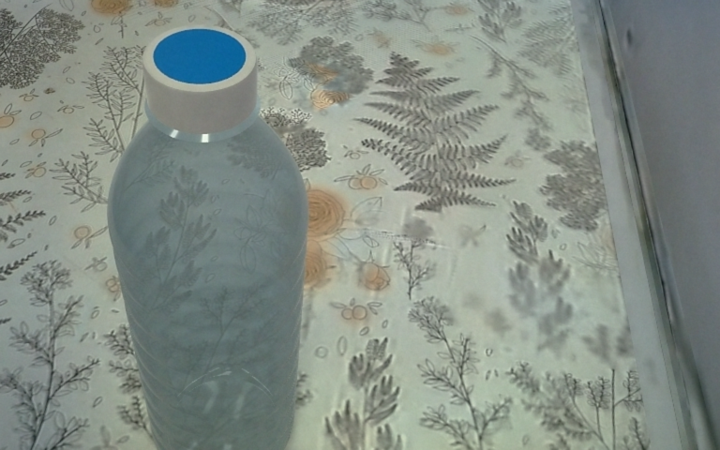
camera-to-pixel [560, 271] distance ... 44.3 cm.
pixel [520, 212] camera depth ... 47.2 cm.
pixel [553, 316]–the translucent bottle near [243, 262] distance ... 24.1 cm.
pixel [546, 196] observed depth ... 48.3 cm.
the translucent bottle near [243, 262] distance to camera ... 22.8 cm.
viewer distance to pixel [553, 316] ... 42.1 cm.
pixel [544, 291] camera distance ... 43.2 cm.
pixel [706, 423]–pixel [520, 212] distance ... 15.3 cm.
